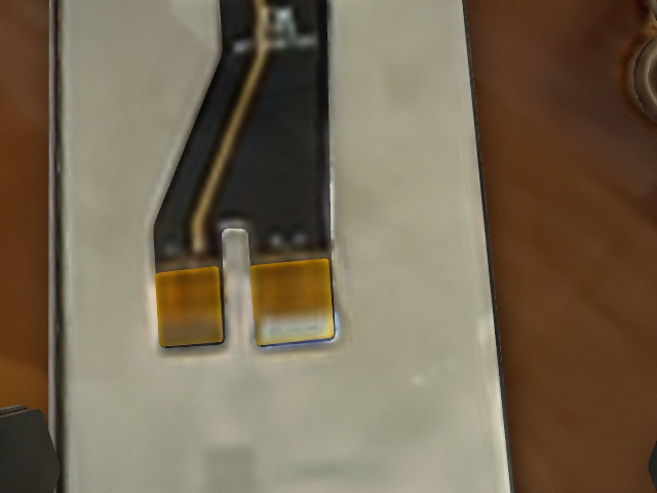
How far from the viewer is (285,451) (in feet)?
0.383

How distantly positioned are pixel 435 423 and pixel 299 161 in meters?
0.048

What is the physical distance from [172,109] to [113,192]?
0.057 ft

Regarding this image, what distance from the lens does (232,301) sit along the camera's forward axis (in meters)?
0.121

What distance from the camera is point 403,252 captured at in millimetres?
122

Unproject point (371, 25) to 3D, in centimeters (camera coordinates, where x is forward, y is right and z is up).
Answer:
(12.9, 0.7, 3.8)

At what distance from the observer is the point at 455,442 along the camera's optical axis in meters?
0.117

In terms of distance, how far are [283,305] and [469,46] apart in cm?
5.6

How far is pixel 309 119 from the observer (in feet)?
0.410

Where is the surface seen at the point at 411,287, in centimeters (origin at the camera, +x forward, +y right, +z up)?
(12.1, 1.4, -0.7)

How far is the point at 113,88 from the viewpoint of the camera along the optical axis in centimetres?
12.7

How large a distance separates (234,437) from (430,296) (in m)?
0.039

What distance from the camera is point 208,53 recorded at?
12.8 cm

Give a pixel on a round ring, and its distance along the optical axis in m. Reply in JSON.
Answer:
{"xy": [649, 101], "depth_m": 0.126}

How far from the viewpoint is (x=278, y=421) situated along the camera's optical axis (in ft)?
0.385
